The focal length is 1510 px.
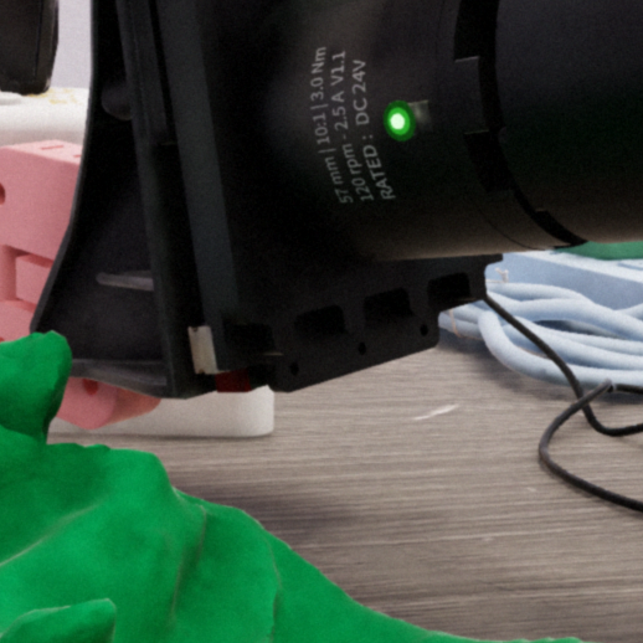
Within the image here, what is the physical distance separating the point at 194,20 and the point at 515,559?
132mm

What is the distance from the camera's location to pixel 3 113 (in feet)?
1.27

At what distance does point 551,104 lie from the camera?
0.23 metres

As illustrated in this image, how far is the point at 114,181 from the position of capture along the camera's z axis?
13.04 inches

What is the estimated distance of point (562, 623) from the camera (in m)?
0.28

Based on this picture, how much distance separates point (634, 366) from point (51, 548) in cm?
29.6

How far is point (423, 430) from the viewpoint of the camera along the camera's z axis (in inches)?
16.85

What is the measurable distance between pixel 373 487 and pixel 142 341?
0.238ft

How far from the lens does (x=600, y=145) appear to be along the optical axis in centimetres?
23.0

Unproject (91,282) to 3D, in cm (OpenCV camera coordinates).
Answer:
(-5.3, -0.9, 34.4)

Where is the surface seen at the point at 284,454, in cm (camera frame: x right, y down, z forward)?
(-1.0, 3.5, 39.6)

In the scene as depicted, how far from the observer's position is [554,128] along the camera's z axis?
0.767 feet

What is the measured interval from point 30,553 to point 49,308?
15.2cm

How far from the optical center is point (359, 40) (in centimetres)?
25.8

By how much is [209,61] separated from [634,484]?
171 mm

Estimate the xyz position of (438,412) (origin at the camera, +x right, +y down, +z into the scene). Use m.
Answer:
(0.034, 0.027, 0.449)

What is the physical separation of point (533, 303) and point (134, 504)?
0.32 meters

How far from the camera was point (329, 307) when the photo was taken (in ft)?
0.97
